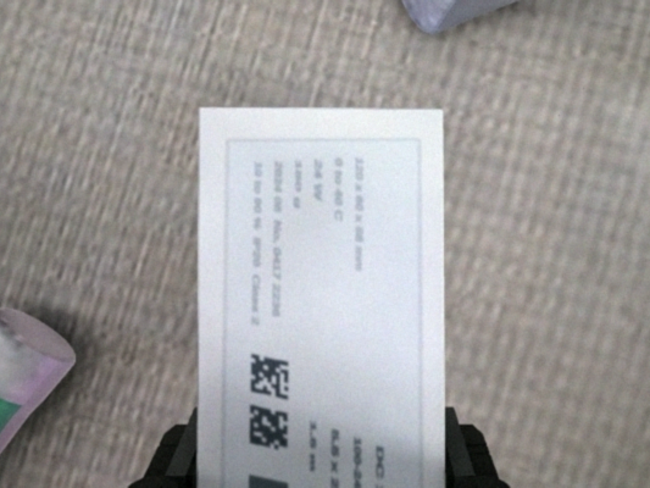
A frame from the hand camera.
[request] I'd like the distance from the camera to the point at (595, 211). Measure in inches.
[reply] 13.5 inches
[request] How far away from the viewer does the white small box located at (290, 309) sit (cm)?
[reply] 17.5 centimetres
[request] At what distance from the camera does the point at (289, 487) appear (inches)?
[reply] 6.8 inches
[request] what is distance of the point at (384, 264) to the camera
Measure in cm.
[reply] 17.6 centimetres
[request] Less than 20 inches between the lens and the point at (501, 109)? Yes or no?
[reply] yes
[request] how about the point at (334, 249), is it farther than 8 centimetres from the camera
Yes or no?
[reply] yes
